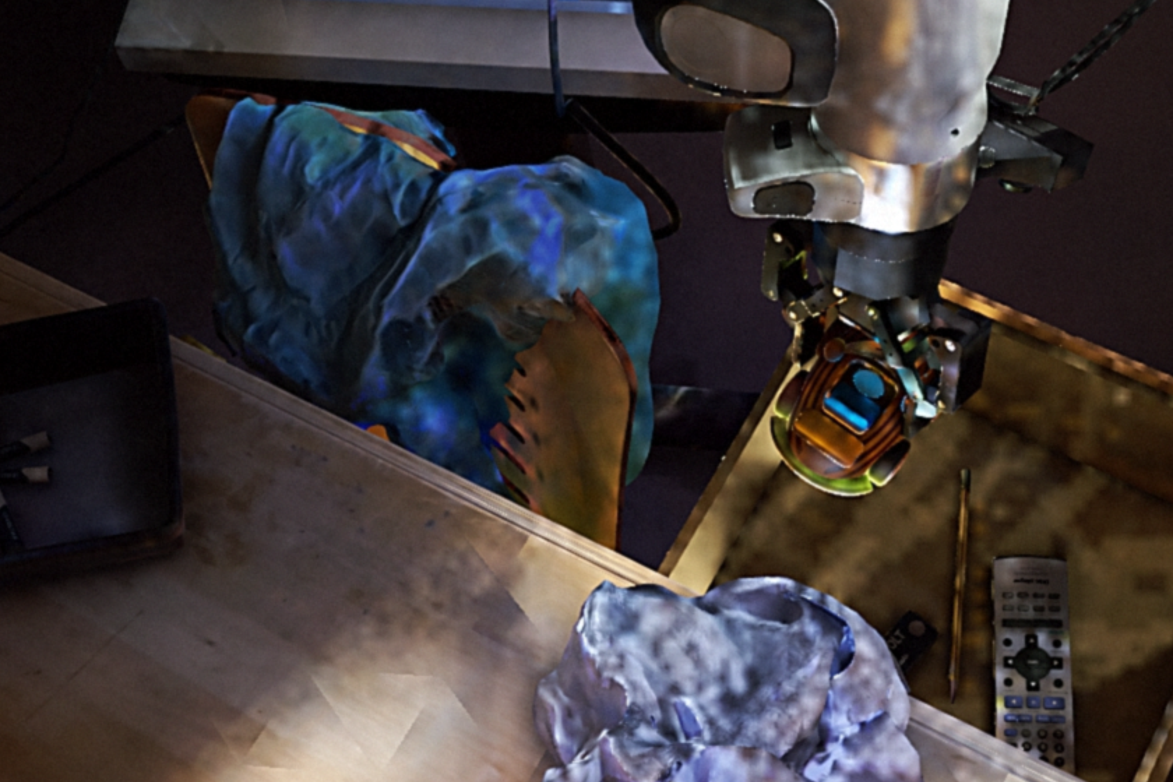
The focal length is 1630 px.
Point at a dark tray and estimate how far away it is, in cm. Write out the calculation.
Location: (105, 356)
Endpoints: (15, 322), (63, 572)
Size in the image = sqrt((63 - 15)**2 + (572 - 322)**2) = 255 px
Physical size ~ 17.1 cm
Distance = focal length * physical size / size in the image = 1630 * 17.1 / 255 = 109.3 cm
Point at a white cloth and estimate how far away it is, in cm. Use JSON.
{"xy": [768, 726], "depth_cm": 85.1}
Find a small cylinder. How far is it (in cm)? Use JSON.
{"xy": [3, 520], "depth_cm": 104.3}
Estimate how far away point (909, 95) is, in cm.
77.0
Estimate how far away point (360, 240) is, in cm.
109.8
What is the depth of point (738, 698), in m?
0.89
